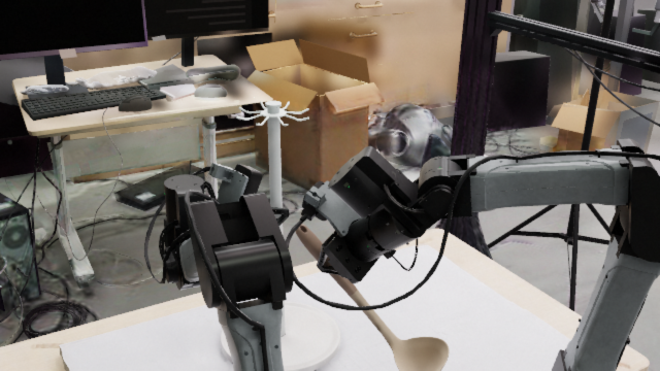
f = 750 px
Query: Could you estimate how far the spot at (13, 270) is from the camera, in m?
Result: 2.48 m
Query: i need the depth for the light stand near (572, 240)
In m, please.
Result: 2.51 m
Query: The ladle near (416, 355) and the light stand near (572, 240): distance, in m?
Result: 1.55 m
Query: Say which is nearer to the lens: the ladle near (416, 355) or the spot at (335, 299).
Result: the ladle near (416, 355)
